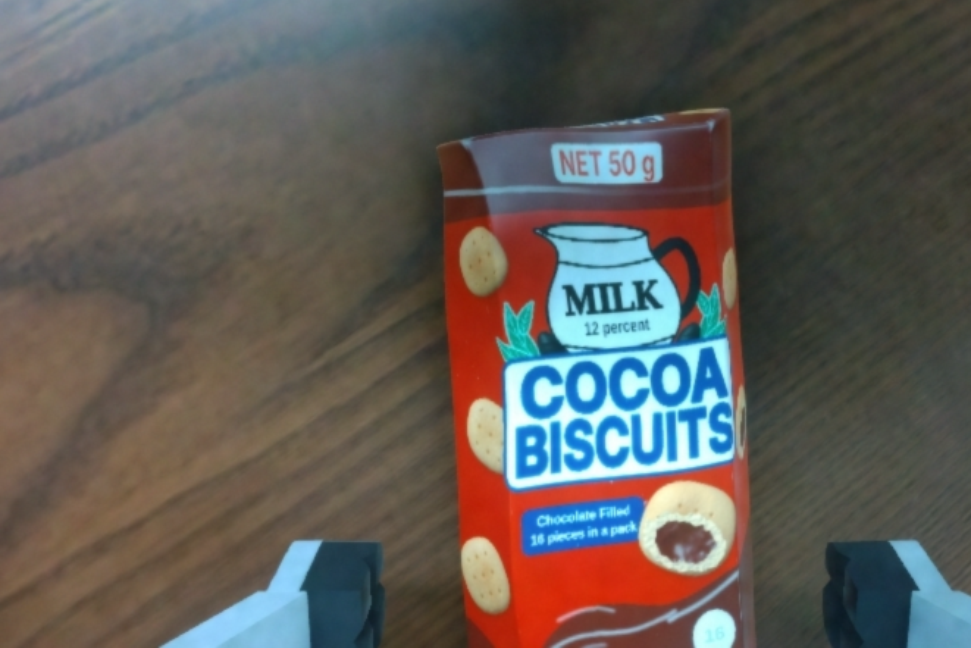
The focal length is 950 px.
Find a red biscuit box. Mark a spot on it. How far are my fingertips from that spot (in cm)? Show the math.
Where the fingertips would meet: at (603, 572), depth ~ 16.5 cm
Red biscuit box: at (560, 484), depth ~ 21.8 cm
Forward = object depth - fingertip depth = 21.8 - 16.5 = 5.3 cm
Right of the fingertips ~ -0.8 cm
Down from the fingertips ~ -0.1 cm
Straight-line distance = sqrt(forward**2 + right**2 + down**2) = sqrt(5.3**2 + (-0.8)**2 + (-0.1)**2) = 5.4 cm
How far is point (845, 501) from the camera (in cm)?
28.6
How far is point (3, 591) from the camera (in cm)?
22.6
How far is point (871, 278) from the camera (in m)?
0.28
